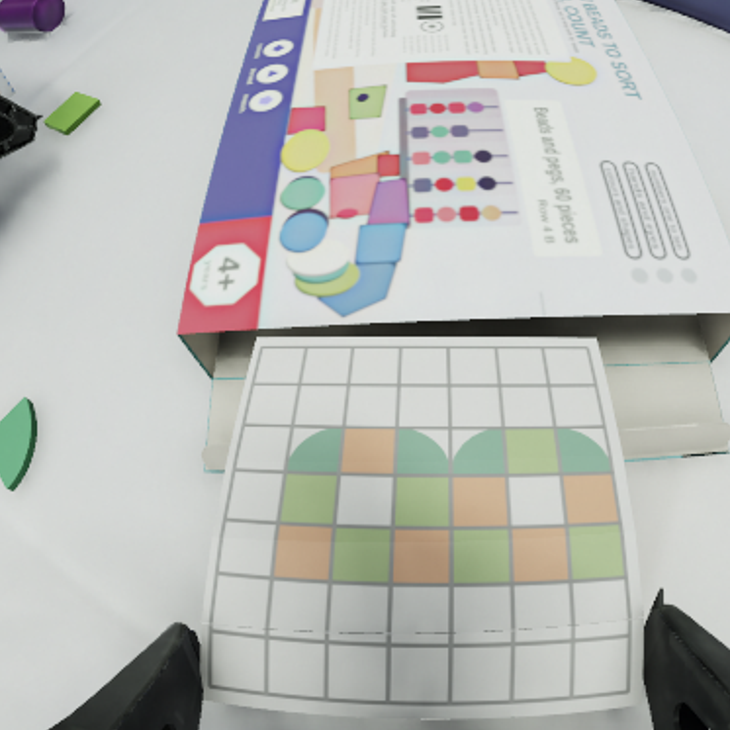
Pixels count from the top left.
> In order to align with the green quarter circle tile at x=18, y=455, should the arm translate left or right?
Left.
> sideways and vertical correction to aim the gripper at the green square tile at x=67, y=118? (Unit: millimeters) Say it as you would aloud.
Left one hundred eighty-two millimetres; up one hundred two millimetres.
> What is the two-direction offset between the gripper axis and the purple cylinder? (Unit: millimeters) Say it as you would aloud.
Left two hundred fifty-two millimetres; up one hundred ninety-four millimetres.
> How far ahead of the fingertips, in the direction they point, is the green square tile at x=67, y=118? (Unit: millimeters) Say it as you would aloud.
Two hundred eight millimetres.
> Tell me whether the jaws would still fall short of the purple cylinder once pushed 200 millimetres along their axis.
Yes.
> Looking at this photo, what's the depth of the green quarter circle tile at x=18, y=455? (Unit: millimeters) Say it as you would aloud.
One hundred sixty-four millimetres.
